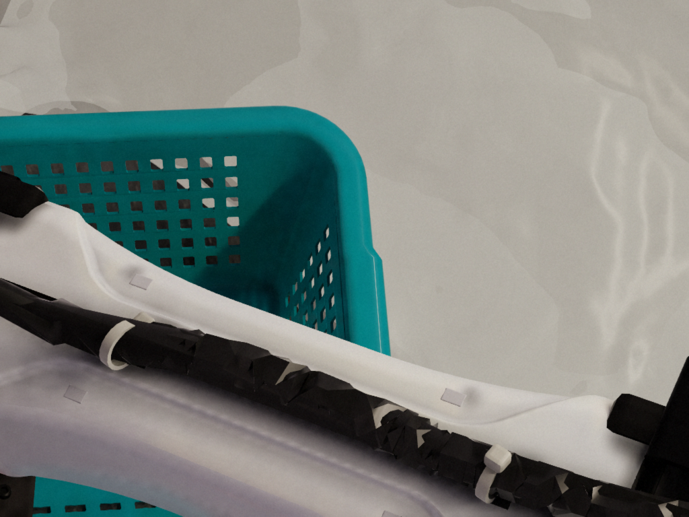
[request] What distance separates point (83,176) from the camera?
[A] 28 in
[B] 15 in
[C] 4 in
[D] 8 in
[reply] A
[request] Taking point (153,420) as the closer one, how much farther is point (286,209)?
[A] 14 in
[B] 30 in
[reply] A
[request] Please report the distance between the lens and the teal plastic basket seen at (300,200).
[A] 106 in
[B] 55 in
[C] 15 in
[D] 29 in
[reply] D
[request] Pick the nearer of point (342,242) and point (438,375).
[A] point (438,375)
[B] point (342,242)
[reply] A
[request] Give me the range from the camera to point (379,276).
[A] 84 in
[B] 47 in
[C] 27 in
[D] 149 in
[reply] C
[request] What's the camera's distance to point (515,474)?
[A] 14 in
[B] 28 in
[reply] A
